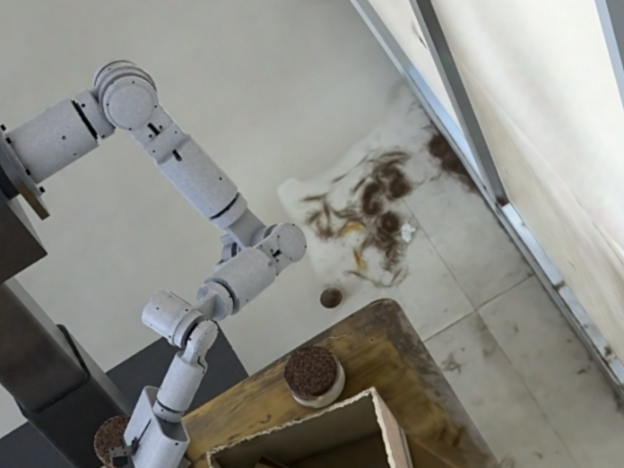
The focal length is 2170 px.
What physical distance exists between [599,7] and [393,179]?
96.92 inches

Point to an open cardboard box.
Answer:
(276, 441)

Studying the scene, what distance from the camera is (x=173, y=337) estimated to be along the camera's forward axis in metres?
3.26

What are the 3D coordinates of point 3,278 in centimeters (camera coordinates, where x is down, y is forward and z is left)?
(7.1, 348.9, 49.3)

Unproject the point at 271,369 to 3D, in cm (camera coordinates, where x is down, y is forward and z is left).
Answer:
(23.5, 376.6, 7.1)

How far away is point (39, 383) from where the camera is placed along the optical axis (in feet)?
12.51

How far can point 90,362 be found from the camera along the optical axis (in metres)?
3.98

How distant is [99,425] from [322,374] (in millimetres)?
530

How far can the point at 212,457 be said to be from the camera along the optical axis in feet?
11.54

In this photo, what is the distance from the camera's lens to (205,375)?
4.49 m

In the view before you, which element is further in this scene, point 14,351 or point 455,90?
point 455,90

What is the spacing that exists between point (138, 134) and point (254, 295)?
0.31 meters

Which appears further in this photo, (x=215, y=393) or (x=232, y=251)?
(x=215, y=393)

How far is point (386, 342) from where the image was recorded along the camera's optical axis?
146.94 inches

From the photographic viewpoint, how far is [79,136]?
3.39 m

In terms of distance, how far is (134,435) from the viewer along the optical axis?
334.3 centimetres

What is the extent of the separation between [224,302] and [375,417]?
1.295 ft
